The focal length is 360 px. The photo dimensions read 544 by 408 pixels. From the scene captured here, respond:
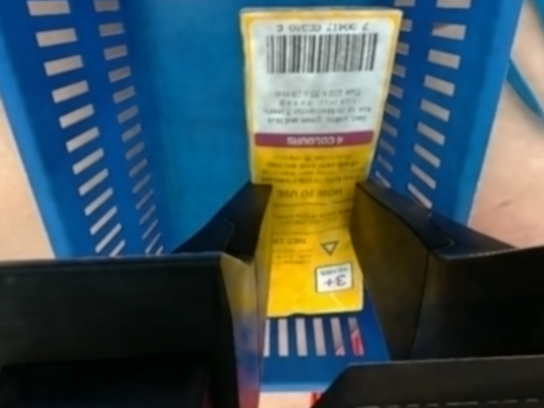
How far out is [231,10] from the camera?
0.117 meters

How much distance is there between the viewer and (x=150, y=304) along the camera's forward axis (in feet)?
0.129

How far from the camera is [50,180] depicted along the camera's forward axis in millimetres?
92

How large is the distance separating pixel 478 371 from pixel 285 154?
74 millimetres

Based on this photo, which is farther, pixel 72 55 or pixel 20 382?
pixel 72 55

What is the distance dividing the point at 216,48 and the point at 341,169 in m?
0.069

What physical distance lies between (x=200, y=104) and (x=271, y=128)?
0.058 meters

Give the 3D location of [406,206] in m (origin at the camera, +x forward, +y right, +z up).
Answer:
(0.079, 0.030, 0.000)

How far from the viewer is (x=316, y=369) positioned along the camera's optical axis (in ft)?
0.449

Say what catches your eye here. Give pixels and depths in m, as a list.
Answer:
- small yellow crayon carton [324, 82]: 0.083 m

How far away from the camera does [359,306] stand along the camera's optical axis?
5.01 inches

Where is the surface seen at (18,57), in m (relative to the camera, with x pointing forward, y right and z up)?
(0.077, -0.057, 0.034)

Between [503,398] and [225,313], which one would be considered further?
[225,313]

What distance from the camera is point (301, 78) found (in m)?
0.083

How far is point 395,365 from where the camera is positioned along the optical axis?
0.071 feet

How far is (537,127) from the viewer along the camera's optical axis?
0.464 feet

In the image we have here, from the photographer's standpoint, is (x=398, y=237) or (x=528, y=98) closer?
(x=398, y=237)

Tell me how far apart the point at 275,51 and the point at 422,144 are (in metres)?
0.054
